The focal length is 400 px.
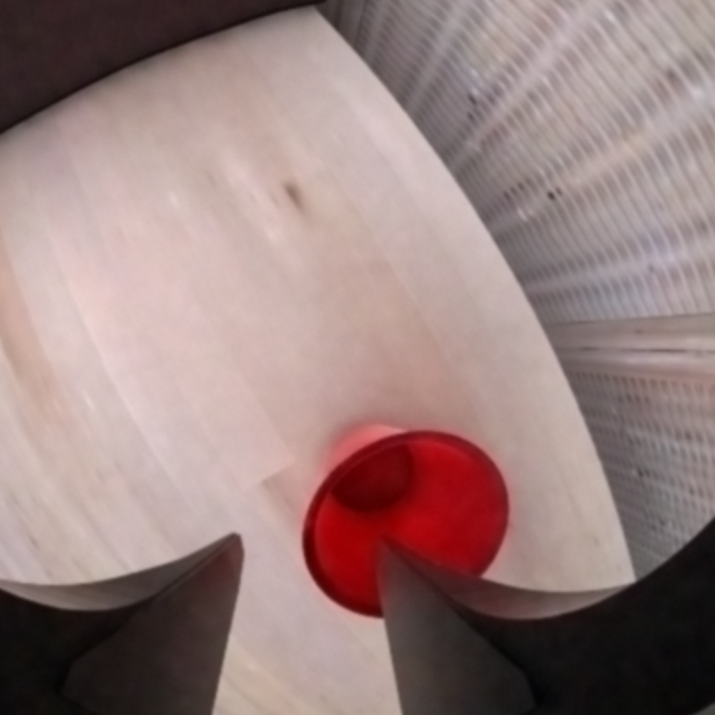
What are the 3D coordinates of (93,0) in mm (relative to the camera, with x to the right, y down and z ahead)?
(-135, -185, 116)

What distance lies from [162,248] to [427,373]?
160 mm

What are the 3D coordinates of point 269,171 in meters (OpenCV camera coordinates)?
(-0.048, -0.103, 0.202)

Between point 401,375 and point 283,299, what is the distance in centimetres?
7.4

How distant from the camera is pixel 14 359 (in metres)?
0.179

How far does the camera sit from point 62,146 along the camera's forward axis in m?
0.178

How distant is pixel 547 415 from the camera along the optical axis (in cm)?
23.3

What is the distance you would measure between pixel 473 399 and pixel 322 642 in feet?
0.589

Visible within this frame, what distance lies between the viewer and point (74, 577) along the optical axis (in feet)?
0.613

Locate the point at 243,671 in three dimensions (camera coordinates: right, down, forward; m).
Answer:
(-0.068, 0.214, 0.206)

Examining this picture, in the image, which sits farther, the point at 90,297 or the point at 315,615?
the point at 315,615

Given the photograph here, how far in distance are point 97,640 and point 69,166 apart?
255 millimetres

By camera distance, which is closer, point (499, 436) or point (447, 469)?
point (447, 469)

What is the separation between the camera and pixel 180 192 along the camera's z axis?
194mm

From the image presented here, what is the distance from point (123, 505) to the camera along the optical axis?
19.3 cm

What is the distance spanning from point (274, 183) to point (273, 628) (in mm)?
265

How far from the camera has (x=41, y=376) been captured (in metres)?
0.182

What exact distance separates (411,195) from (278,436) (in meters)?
0.152

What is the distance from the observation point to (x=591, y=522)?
0.243 metres

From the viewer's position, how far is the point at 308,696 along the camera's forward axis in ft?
0.701

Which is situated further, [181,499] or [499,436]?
[499,436]
